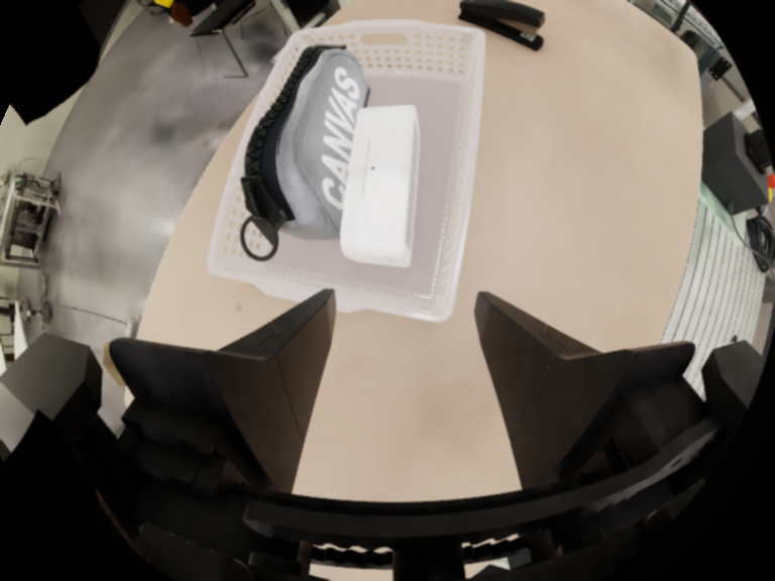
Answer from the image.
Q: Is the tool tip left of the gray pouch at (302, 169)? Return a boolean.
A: false
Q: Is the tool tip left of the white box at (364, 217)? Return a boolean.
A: false
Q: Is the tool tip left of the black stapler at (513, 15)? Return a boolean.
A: true
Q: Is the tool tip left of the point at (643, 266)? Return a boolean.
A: true
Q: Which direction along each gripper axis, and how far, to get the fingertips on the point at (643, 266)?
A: 27.4 cm right, 2.9 cm down, 12.2 cm forward
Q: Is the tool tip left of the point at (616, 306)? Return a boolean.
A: true
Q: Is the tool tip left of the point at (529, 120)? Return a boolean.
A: true
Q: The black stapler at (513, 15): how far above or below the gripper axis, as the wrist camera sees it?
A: 25.7 cm up
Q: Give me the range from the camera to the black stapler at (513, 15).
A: 22.2 cm
